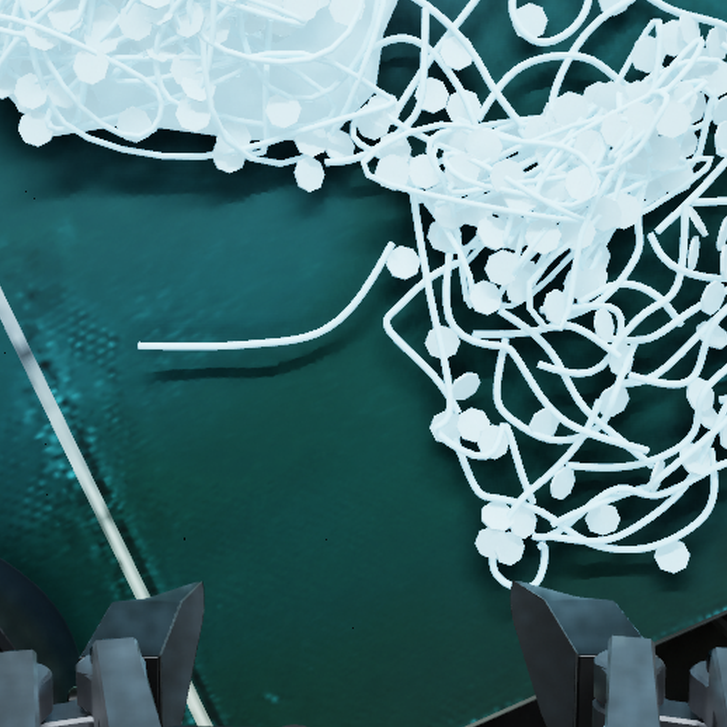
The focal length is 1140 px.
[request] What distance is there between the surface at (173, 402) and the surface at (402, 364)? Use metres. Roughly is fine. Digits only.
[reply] 0.08
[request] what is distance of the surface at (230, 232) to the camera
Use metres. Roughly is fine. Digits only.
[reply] 0.37
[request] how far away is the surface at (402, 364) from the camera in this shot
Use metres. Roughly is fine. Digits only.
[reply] 0.37
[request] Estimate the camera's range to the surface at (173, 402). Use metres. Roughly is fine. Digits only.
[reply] 0.37
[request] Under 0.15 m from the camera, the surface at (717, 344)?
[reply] No.
